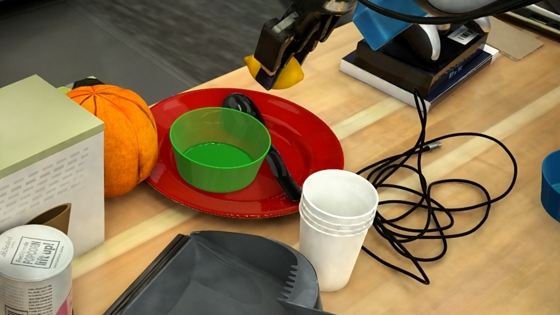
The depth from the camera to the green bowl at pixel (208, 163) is 1.201 m.
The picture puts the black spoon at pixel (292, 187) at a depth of 1.152 m.
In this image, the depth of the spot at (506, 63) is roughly 1.499 m.
